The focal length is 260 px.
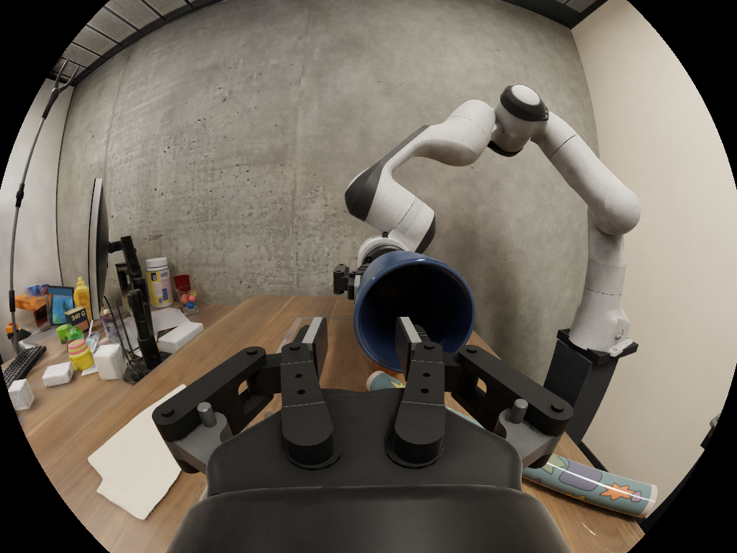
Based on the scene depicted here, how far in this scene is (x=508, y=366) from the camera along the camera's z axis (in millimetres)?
88

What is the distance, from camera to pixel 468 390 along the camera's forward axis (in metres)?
0.102

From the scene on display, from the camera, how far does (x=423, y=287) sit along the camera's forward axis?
0.864ft

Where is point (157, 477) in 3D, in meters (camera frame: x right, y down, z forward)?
(-0.250, 0.238, 0.170)

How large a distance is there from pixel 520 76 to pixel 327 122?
2.940 feet

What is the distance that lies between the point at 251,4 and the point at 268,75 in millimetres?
555

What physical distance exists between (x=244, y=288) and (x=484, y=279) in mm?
963

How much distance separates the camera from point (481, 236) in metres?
0.937

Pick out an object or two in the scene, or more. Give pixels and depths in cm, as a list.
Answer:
- clear cup (191, 307): 83.1 cm
- wipes canister (156, 265): 84.6 cm
- monitor (98, 230): 42.7 cm
- blue wrapping paper roll (558, 470): 17.3 cm
- large white cube (108, 363): 36.5 cm

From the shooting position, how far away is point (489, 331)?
101.9 cm

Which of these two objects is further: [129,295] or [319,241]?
[319,241]

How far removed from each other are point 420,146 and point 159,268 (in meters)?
1.089

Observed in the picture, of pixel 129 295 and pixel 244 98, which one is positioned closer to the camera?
pixel 129 295

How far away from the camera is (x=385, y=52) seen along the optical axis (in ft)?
2.551

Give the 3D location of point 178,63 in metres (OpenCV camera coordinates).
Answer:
(-0.946, -1.060, 0.730)

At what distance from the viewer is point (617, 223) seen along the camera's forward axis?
0.347 metres

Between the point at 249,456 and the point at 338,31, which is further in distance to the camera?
the point at 338,31

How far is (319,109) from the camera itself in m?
0.830
